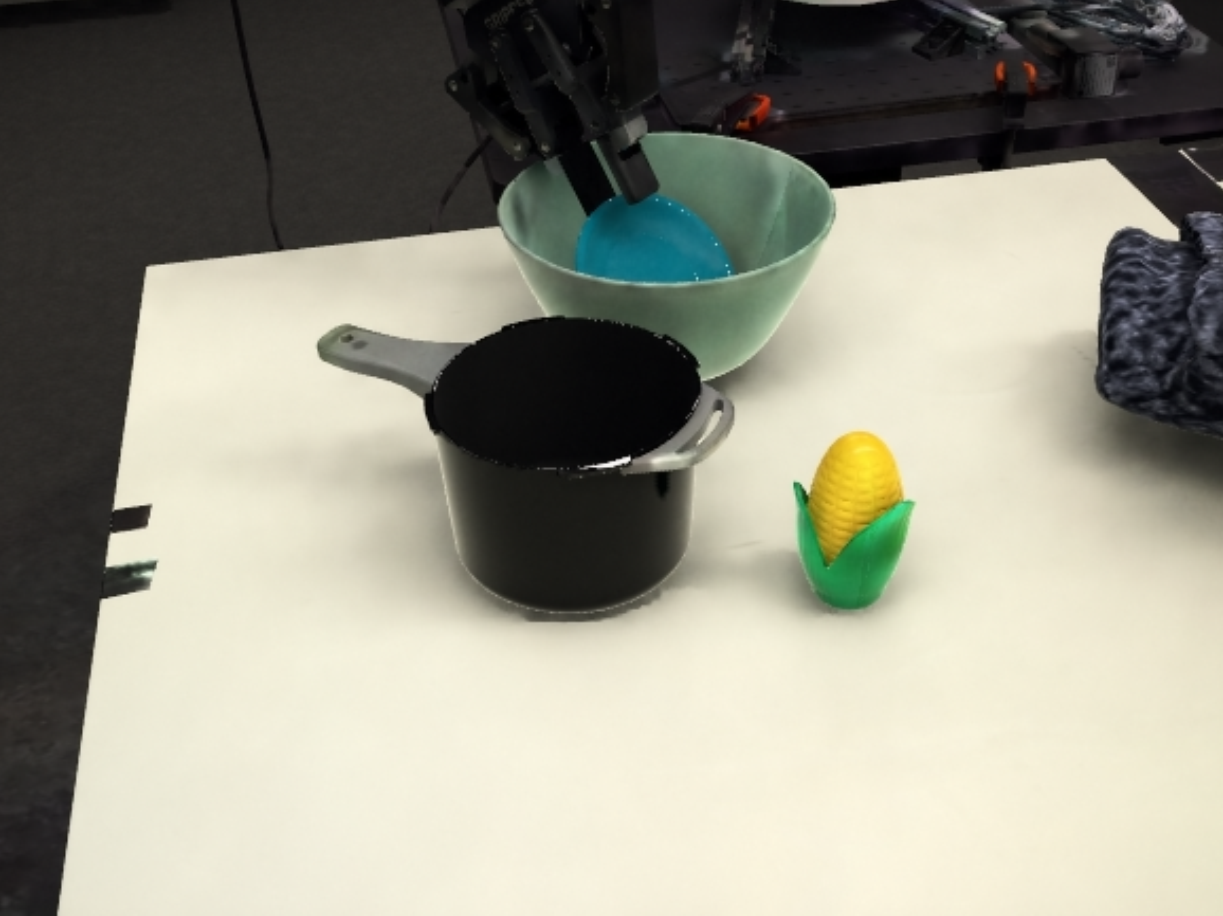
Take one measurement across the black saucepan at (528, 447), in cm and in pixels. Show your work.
Physical size ≈ 13.0 cm
Opposite edges: (523, 321), (535, 609)
Apparent size = √((535 − 523)² + (609 − 321)²) = 288 px
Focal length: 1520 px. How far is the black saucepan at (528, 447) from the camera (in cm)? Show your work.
Distance = focal length × physical size ÷ apparent size = 1520 × 13.0 ÷ 288 = 68.6 cm
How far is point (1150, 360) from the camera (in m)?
0.67
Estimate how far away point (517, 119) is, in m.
0.80
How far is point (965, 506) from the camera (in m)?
0.68
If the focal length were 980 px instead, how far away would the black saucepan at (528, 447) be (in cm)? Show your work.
Distance = focal length × physical size ÷ apparent size = 980 × 13.0 ÷ 288 = 44.2 cm
